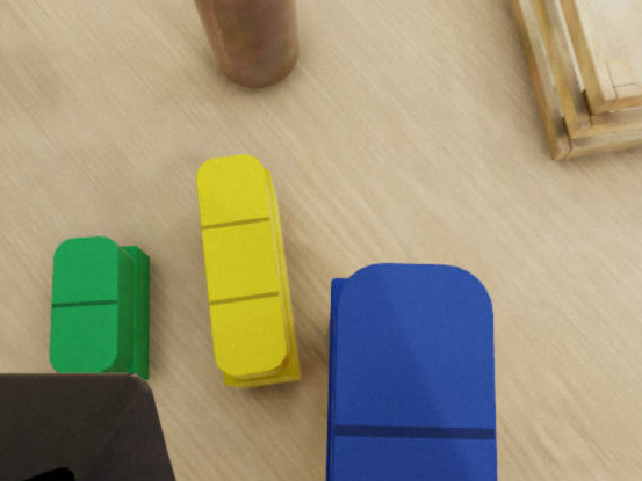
In three-dimensional space, how far apart are the green building block at column 114, row 290 and point column 63, row 451 in m? No need to be exact. 0.24
In three-dimensional space, how far apart are the yellow building block at column 258, row 308 and point column 412, row 429 in m? No need to be exact. 0.13
In three-dimensional space, how far apart are point column 601, row 438 and point column 318, row 238 in m? No need to be exact. 0.17
In three-dimensional space, how far apart are point column 476, row 66 and point column 114, row 318 in m? No need to be exact. 0.23
Report the depth value at the green building block at column 114, row 290. Measure in m. No need to be exact. 0.24
